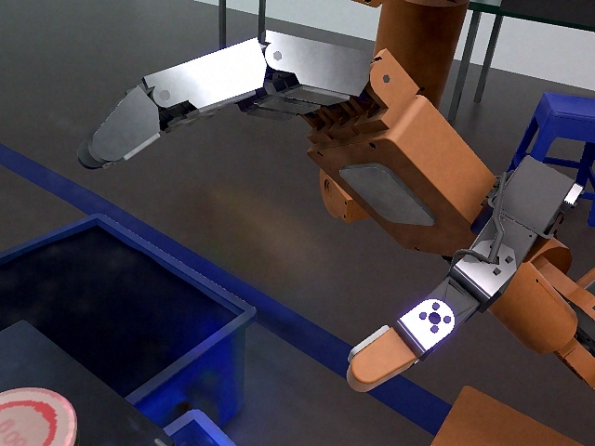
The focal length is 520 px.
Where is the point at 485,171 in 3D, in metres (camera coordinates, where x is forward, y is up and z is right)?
(0.326, 0.032, 0.118)

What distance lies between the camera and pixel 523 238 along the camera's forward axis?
0.926 feet

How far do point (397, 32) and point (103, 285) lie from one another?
944 mm

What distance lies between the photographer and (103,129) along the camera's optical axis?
239 mm

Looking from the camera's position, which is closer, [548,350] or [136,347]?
[548,350]

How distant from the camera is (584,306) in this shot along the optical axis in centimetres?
43.1

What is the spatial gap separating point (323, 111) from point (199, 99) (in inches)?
5.11

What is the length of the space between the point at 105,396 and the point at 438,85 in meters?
0.417

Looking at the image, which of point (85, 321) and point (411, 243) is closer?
point (411, 243)

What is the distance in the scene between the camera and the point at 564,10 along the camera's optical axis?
0.342m

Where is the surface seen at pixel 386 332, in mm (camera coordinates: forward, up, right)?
(263, -55, 45)

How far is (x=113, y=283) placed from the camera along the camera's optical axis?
1200 millimetres

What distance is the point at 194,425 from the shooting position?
936 millimetres

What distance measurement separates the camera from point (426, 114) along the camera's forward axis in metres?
0.305

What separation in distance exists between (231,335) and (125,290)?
284mm

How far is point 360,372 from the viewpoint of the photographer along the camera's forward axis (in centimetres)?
25.3

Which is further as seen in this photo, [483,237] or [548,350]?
[548,350]

